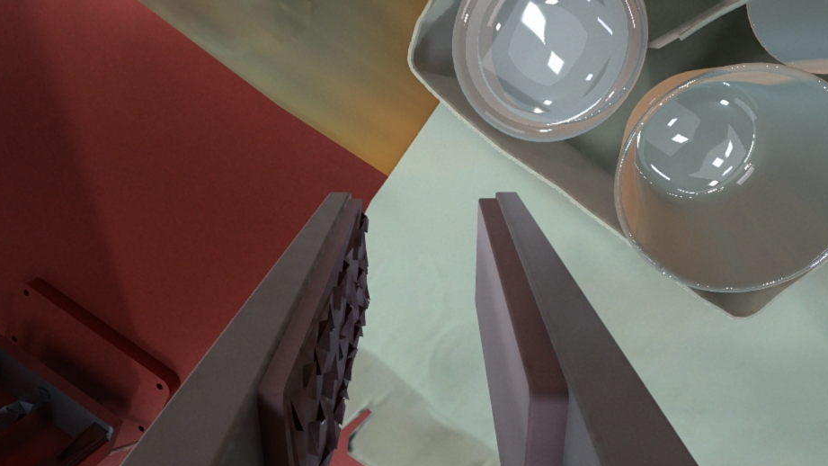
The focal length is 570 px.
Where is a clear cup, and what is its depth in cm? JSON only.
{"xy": [707, 167], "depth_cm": 17.1}
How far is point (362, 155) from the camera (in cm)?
21.5
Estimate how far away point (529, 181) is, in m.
0.199
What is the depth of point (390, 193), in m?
0.214
